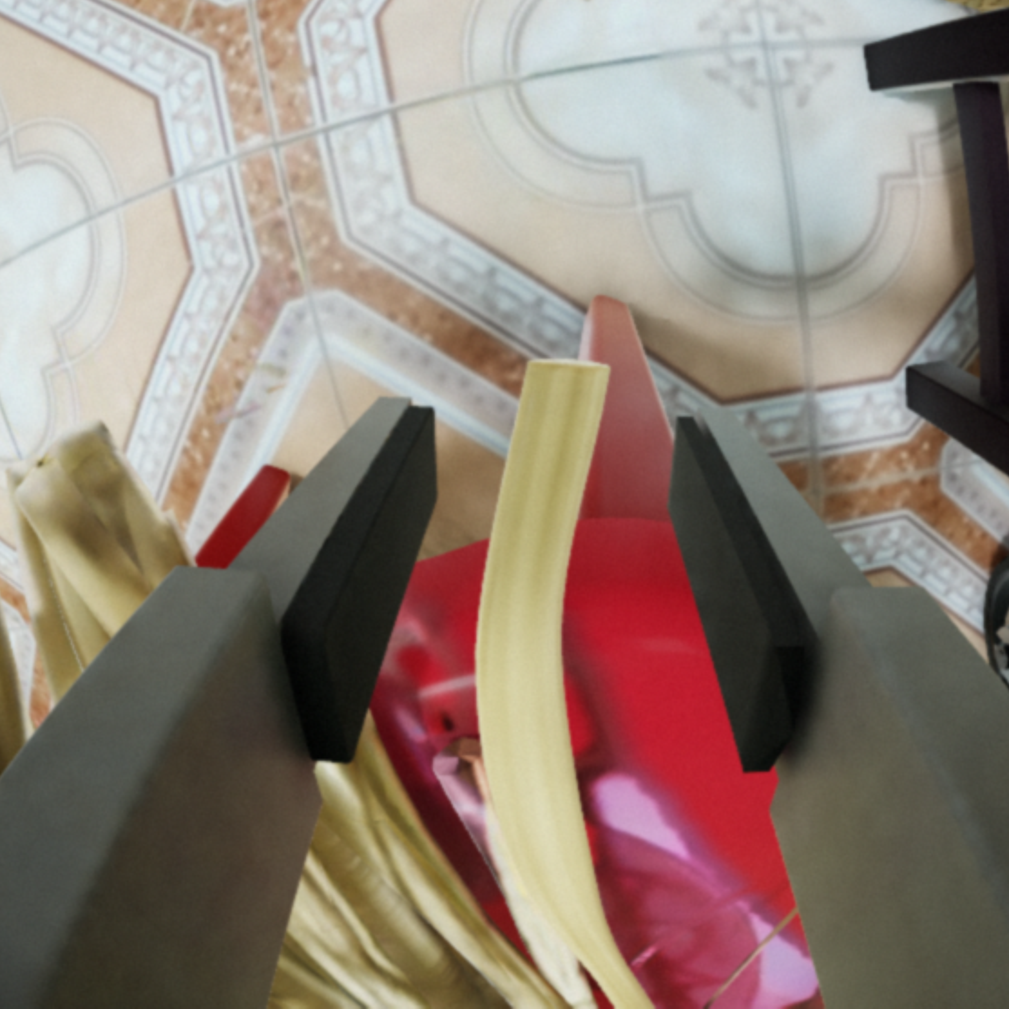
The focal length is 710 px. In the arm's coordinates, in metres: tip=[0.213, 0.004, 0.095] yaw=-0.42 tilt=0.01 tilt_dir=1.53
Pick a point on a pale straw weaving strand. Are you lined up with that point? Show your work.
Pale straw weaving strand: pixel (564, 888)
Where the gripper would land: (554, 420)
Gap right in the image ≈ 0.004 m
Gap up in the image ≈ -0.111 m
Image right, in the arm's axes = (cos(yaw), sin(yaw)) = (cos(-0.42), sin(-0.42)) = (0.913, -0.408)
Image up, in the arm's axes = (-sin(yaw), cos(yaw)) = (0.408, 0.913)
Move = gap right · image right + gap up · image up = 0.004 · (0.913, -0.408) + (-0.111) · (0.408, 0.913) = (-0.042, -0.103) m
Goal = tip + move = (0.213, 0.004) + (-0.042, -0.103) = (0.171, -0.099) m
Length of the move = √((-0.042)² + (-0.103)²) = 0.111 m
Lined up (within 0.02 m)? 0.111 ≥ 0.02, so no
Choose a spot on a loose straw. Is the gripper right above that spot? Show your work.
Loose straw: pixel (392, 855)
Where the gripper would land: (554, 420)
Gap right in the image ≈ -0.033 m
Gap up in the image ≈ -0.095 m
Image right, in the arm's axes = (cos(yaw), sin(yaw)) = (cos(-0.42), sin(-0.42)) = (0.913, -0.408)
Image up, in the arm's axes = (-sin(yaw), cos(yaw)) = (0.408, 0.913)
Move = gap right · image right + gap up · image up = -0.033 · (0.913, -0.408) + (-0.095) · (0.408, 0.913) = (-0.069, -0.073) m
Goal = tip + move = (0.213, 0.004) + (-0.069, -0.073) = (0.144, -0.069) m
Length of the move = √((-0.069)² + (-0.073)²) = 0.100 m
Lined up (within 0.02 m)? 0.100 ≥ 0.02, so no
